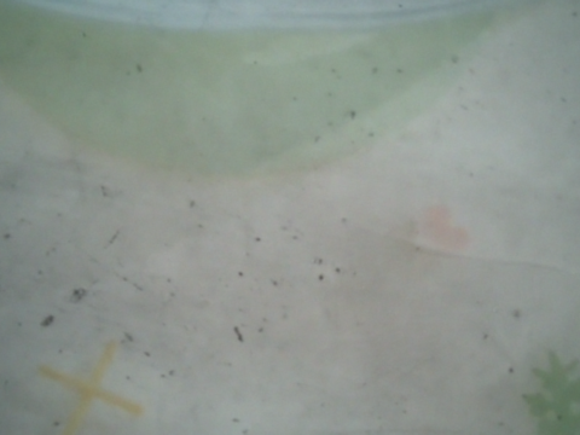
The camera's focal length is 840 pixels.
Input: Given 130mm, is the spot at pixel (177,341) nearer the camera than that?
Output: No.
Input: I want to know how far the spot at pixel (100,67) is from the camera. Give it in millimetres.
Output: 285mm.
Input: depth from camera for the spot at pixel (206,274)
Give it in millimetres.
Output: 261mm.
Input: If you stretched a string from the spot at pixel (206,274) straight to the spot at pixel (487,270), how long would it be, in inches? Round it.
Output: 3in.
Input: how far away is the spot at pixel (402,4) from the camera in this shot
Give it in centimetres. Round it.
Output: 29cm.
